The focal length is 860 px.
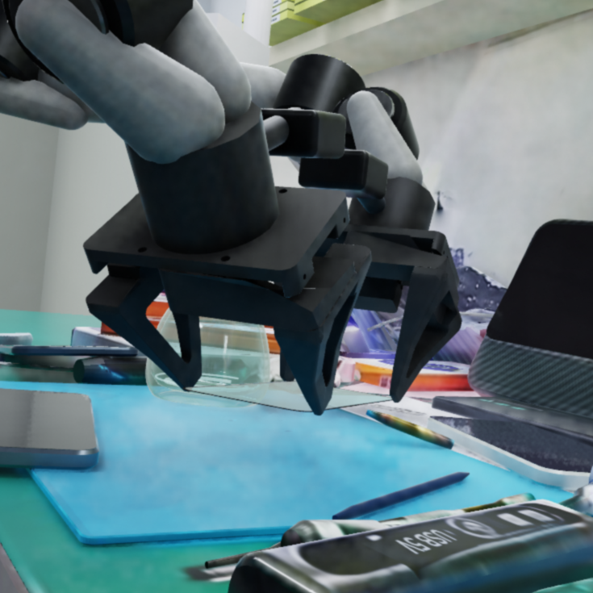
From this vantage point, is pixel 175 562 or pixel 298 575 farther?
pixel 175 562

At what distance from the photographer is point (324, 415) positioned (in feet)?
1.795

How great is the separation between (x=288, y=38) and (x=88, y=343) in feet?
1.793

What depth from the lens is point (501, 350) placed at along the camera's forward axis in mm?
722

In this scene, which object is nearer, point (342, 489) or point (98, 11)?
point (98, 11)

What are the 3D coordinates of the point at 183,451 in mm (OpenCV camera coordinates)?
(-52, 71, 397)

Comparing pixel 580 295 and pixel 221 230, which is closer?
pixel 221 230

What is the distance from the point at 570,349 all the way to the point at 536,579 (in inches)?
18.92

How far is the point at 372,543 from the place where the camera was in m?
0.206

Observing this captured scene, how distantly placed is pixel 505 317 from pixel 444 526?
1.743 ft

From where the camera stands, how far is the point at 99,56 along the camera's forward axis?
30.6 centimetres

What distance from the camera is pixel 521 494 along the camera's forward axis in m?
0.342

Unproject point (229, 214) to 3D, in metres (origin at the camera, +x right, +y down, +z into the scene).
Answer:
(-0.027, -0.033, 0.345)

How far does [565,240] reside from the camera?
739 millimetres

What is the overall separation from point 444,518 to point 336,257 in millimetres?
175

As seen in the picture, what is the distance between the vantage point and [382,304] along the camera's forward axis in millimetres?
584

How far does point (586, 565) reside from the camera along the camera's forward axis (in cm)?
23.8
